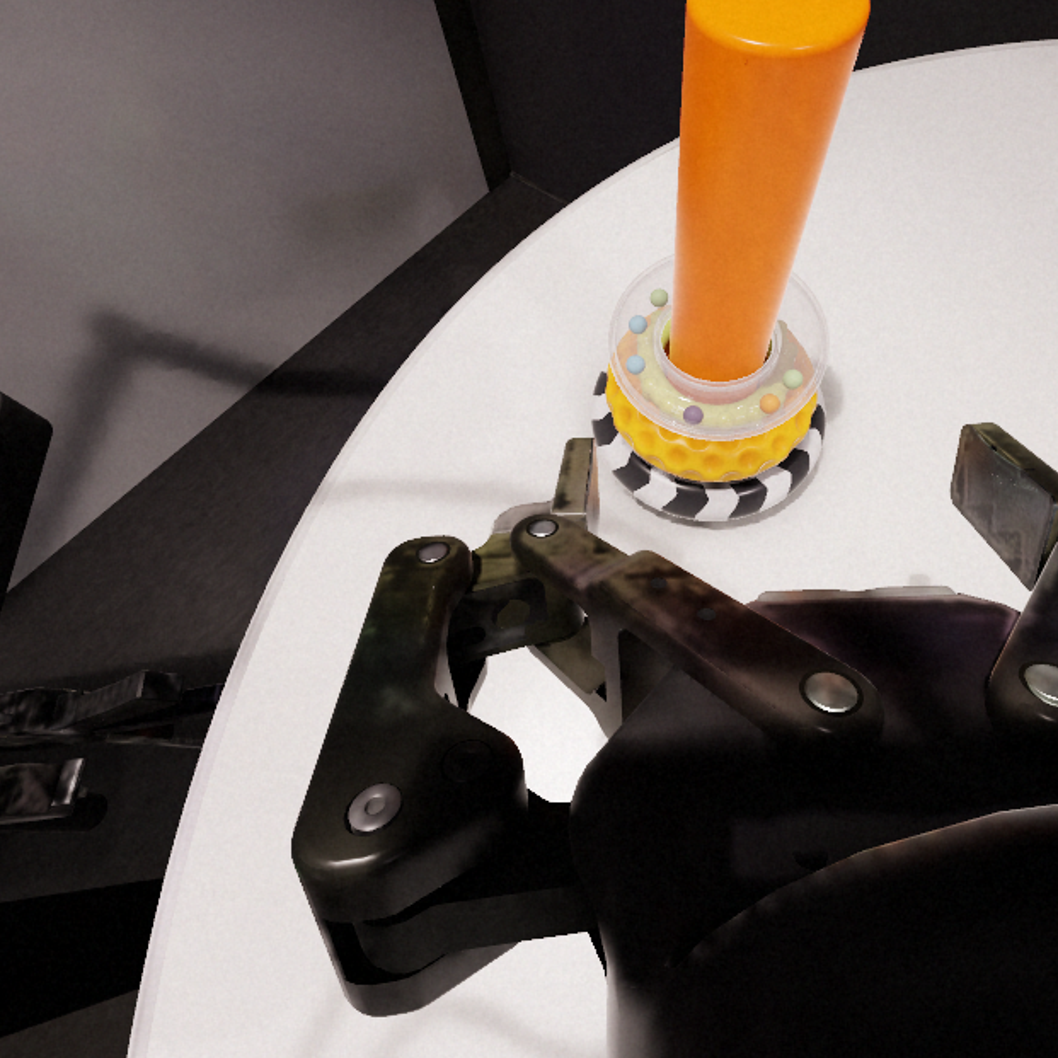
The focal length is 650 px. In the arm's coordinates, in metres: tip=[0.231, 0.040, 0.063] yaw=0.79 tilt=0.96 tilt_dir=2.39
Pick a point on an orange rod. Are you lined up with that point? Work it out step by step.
Orange rod: pixel (799, 5)
Going straight down, the gripper lands at: (729, 577)
Error right in the picture ≈ 0.006 m
Error up in the picture ≈ 0.066 m
Picture right, in the arm's axes = (cos(yaw), sin(yaw)) = (cos(0.79), sin(0.79)) = (0.704, 0.710)
Picture up, in the arm's axes = (-sin(yaw), cos(yaw)) = (-0.710, 0.704)
Move = error right × picture right + error up × picture up = 0.006 × (0.704, 0.710) + 0.066 × (-0.710, 0.704) = (-0.043, 0.051) m
New position = tip + move = (0.231, 0.040) + (-0.043, 0.051) = (0.188, 0.091) m
Distance to move = √((-0.043)² + 0.051²) = 0.067 m
Lined up (within 0.02 m)? 0.067 ≥ 0.02, so no
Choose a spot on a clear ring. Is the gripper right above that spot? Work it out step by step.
Clear ring: pixel (641, 356)
Going straight down, the gripper lands at: (729, 577)
Error right in the picture ≈ -0.033 m
Error up in the picture ≈ 0.059 m
Picture right, in the arm's axes = (cos(yaw), sin(yaw)) = (cos(0.79), sin(0.79)) = (0.704, 0.710)
Picture up, in the arm's axes = (-sin(yaw), cos(yaw)) = (-0.710, 0.704)
Move = error right × picture right + error up × picture up = -0.033 × (0.704, 0.710) + 0.059 × (-0.710, 0.704) = (-0.065, 0.018) m
New position = tip + move = (0.231, 0.040) + (-0.065, 0.018) = (0.166, 0.058) m
Distance to move = √((-0.065)² + 0.018²) = 0.067 m
Lined up (within 0.02 m)? 0.067 ≥ 0.02, so no
